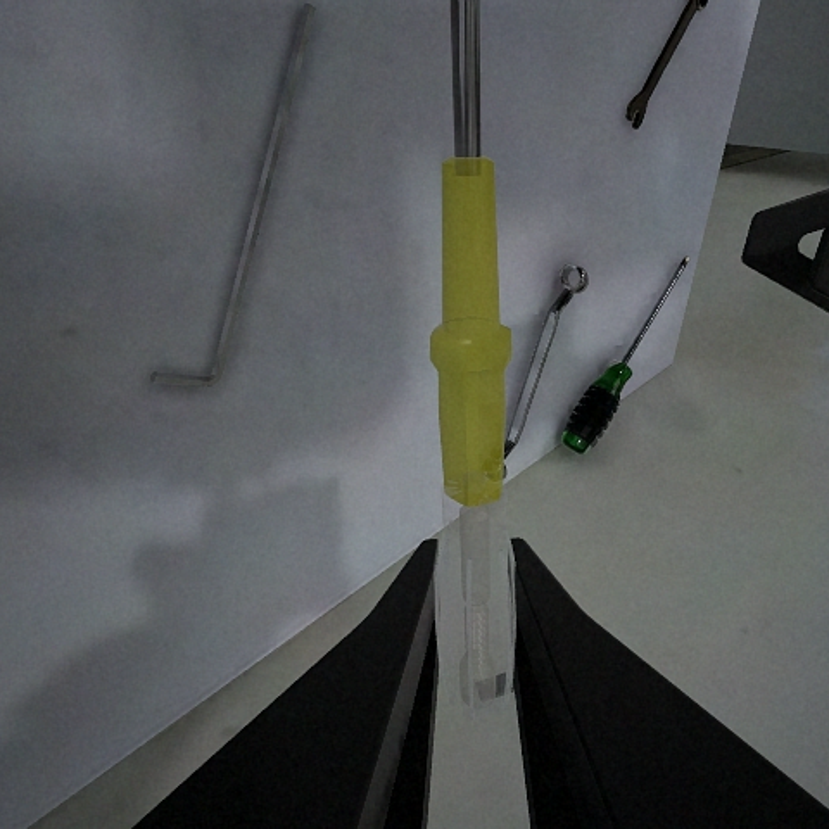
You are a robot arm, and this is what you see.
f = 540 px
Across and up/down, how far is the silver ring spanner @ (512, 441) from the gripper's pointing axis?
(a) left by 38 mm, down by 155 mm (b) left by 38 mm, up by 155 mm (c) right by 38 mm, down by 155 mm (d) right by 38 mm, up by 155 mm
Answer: (c)
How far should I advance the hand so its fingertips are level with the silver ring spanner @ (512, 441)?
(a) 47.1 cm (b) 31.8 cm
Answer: (b)
